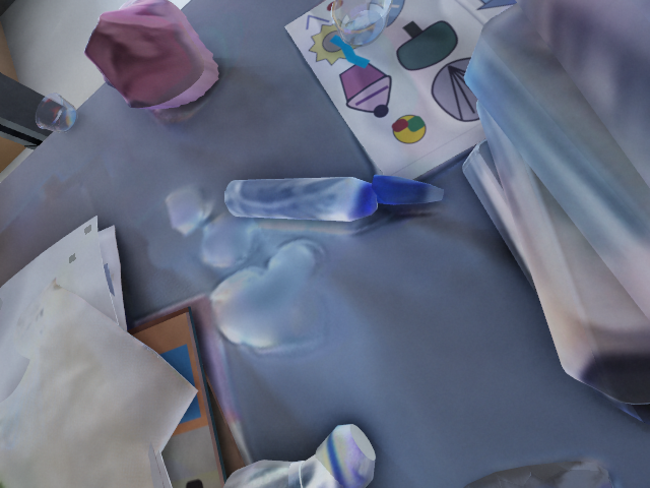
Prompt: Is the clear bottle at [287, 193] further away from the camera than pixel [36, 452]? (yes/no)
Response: No

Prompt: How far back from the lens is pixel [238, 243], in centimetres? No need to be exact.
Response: 18

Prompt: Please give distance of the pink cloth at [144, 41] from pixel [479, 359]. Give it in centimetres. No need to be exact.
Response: 32

